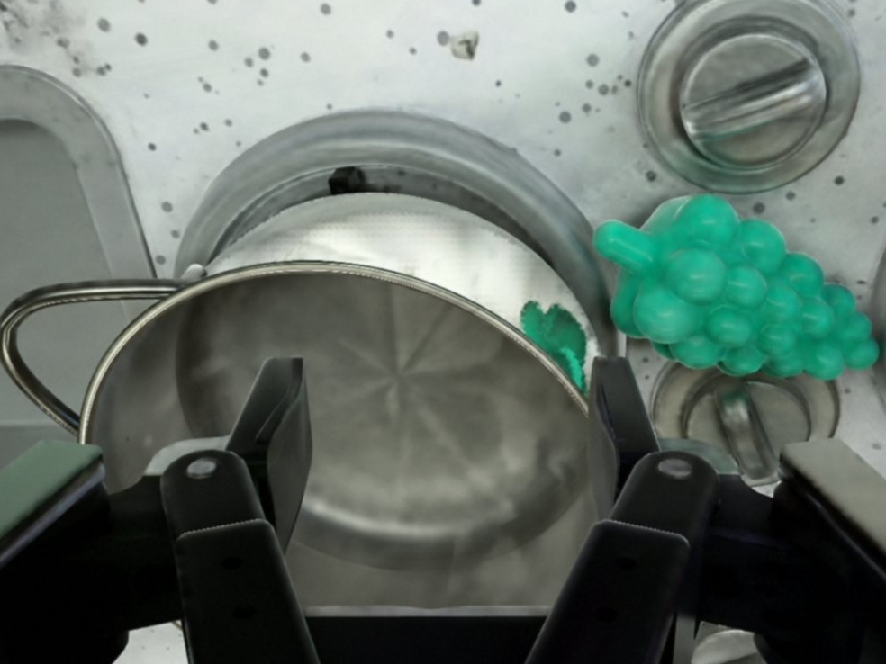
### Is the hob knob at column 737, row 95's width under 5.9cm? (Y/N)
Y

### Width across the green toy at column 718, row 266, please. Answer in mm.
40mm or so.

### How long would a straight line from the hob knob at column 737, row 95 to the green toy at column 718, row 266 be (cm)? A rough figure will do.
approx 4cm

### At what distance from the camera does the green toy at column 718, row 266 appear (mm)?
Its depth is about 244mm.

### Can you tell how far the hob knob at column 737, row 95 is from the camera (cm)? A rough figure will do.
24cm.

